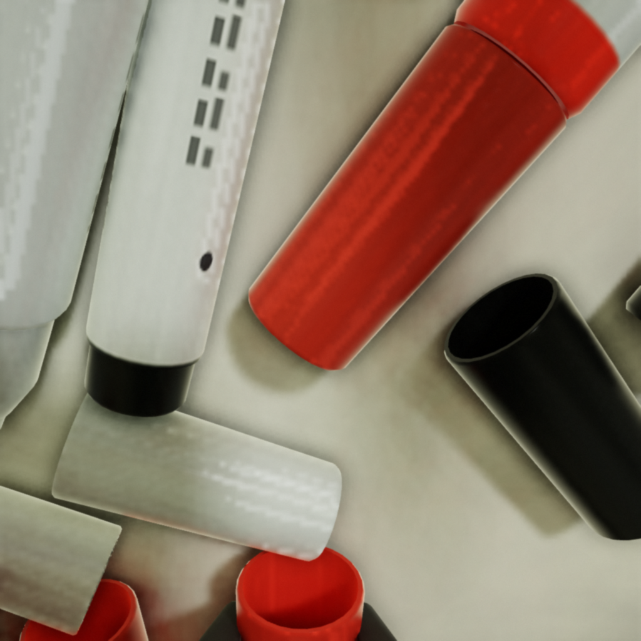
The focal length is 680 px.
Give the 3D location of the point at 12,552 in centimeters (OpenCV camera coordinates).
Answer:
(-4.1, 3.1, 9.0)

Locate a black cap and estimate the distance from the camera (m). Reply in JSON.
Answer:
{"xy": [557, 366], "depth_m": 0.080}

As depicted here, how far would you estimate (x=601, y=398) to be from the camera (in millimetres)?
83

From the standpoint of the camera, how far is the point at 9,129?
0.07 m

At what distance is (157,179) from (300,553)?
52 mm

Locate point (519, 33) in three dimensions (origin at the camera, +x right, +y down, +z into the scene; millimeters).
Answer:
(20, -29, 68)

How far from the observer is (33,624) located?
10.1 centimetres

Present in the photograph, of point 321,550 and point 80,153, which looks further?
point 321,550

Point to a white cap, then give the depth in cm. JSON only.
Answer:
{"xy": [242, 468], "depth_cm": 8.9}

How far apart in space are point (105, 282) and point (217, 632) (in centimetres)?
4.9

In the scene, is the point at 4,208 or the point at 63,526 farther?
the point at 63,526

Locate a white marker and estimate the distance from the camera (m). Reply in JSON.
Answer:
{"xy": [163, 266], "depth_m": 0.077}

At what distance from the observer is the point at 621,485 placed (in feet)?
0.28

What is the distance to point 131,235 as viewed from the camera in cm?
7.6

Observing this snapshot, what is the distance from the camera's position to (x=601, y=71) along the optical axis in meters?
0.07

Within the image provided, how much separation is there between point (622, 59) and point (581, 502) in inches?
2.19

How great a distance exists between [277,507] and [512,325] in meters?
0.04

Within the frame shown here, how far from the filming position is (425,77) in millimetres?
73

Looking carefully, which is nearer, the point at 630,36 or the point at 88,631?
the point at 630,36

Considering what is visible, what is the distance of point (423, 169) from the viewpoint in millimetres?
72
